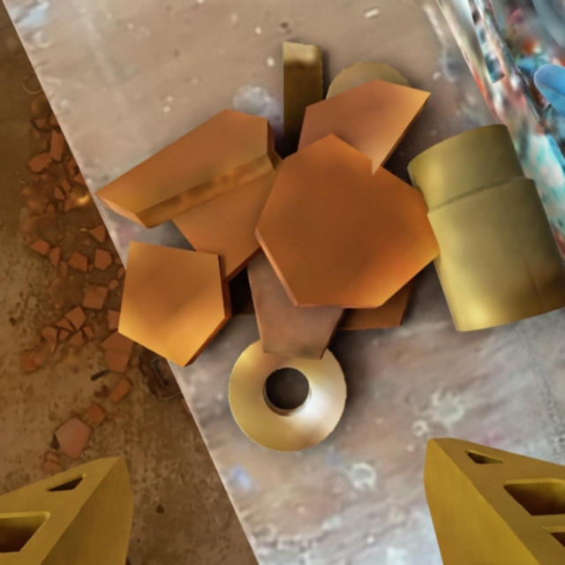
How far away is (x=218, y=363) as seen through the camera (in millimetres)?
190

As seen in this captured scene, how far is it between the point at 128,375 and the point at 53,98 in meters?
0.75

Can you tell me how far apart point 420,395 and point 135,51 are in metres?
0.19

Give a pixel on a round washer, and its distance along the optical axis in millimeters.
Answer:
(320, 417), 172 millimeters

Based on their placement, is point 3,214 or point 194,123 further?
point 3,214

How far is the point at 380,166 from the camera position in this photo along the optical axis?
0.17m

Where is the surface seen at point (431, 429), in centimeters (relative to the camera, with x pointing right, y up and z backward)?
(6.1, -6.0, -18.6)

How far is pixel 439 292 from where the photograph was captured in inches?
7.57

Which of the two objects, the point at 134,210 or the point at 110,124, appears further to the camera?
the point at 110,124

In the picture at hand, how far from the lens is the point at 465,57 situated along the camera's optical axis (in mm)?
199

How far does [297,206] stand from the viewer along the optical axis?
6.48 inches

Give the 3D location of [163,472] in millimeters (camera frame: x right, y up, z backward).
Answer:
(-223, -357, -856)

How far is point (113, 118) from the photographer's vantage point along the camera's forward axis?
0.20m

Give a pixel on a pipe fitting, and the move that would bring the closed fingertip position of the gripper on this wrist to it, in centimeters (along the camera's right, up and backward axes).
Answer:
(489, 187), offset (7.1, 6.9, -6.1)

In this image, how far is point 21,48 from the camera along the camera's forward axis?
95.3cm

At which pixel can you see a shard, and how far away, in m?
(229, 153), 0.174 m

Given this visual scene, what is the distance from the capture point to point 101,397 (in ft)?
2.86

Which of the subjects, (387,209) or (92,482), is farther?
(387,209)

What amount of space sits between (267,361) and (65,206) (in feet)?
2.87

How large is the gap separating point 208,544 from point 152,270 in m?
0.83
